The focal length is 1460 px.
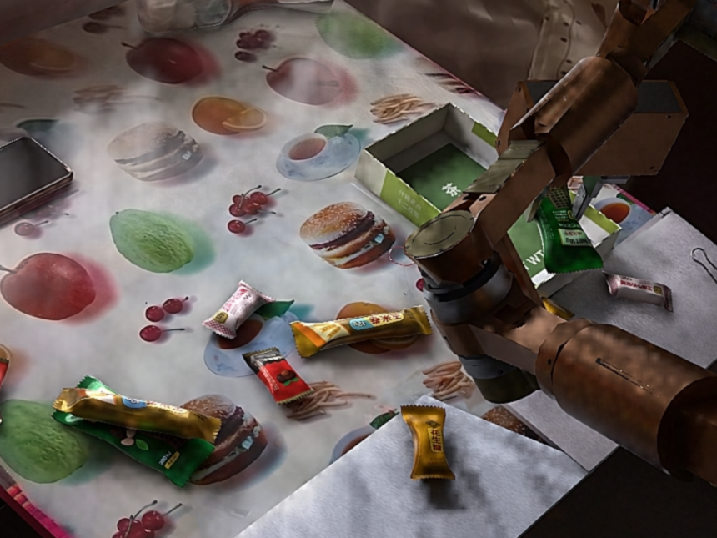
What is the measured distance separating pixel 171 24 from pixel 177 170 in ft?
0.789

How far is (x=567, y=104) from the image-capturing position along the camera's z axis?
111.4cm

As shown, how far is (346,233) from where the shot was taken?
1.511 meters

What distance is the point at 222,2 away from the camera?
5.602ft

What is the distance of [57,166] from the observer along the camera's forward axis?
1.477 meters

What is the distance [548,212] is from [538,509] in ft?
0.995

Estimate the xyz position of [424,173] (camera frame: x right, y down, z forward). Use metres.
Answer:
(0.073, -0.105, 1.603)

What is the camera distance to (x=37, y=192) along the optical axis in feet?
4.739

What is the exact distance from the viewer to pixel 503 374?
1.080 metres

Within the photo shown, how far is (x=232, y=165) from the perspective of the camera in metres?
1.551

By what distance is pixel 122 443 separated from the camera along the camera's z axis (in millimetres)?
1244

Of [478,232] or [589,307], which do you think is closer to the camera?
[478,232]

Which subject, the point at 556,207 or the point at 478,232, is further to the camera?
the point at 556,207

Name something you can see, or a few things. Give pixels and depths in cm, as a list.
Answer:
- phone (12, 188): 144.1 cm
- green biscuit pack (566, 251): 140.6 cm
- long gold snack stick (368, 329): 139.3 cm
- gold snack pack (112, 409): 123.8 cm

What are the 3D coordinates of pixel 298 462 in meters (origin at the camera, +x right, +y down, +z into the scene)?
(-0.053, 0.171, 1.284)

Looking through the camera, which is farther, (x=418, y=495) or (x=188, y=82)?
(x=188, y=82)

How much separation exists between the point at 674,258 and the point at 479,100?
0.311 metres

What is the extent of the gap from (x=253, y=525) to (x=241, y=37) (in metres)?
0.701
